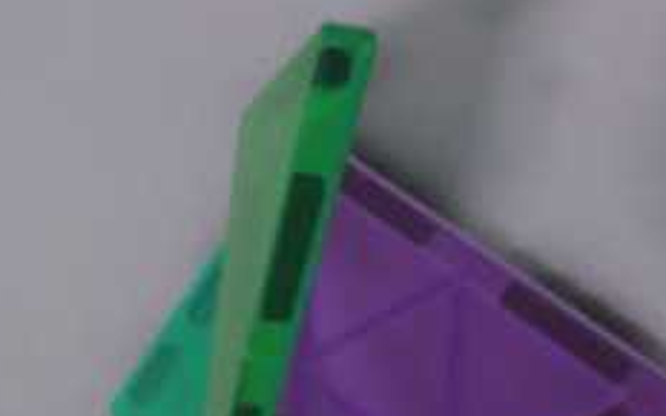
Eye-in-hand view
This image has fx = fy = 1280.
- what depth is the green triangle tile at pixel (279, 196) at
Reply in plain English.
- Roughly 0.139 m.
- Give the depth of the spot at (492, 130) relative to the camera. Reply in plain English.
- It's 0.169 m away.
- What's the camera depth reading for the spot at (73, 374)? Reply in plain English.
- Close to 0.278 m.
